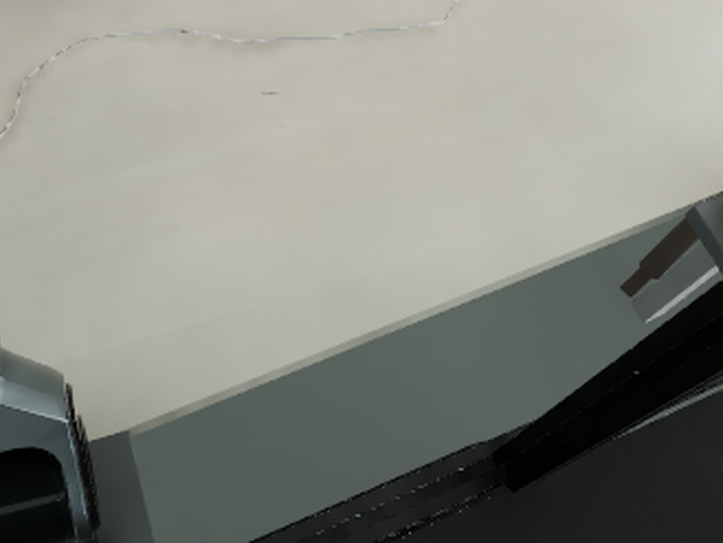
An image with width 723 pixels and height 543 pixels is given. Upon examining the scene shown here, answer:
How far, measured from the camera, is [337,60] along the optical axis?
2.484ft

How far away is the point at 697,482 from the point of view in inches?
26.56

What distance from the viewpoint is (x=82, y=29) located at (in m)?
0.727

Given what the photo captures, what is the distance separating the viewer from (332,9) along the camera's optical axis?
2.550ft

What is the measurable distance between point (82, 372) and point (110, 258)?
0.276 ft

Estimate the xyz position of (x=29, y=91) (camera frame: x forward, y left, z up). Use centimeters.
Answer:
(69.8, 25.1, 13.7)

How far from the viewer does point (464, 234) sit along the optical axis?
28.09 inches

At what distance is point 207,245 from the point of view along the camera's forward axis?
67.3 cm

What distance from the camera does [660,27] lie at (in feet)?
2.729

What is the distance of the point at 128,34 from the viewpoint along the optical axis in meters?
0.730

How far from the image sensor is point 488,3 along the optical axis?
809 mm

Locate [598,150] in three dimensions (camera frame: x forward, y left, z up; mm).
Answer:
(766, -195, 101)

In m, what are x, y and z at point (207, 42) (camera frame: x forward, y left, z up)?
(0.742, 0.124, 0.185)
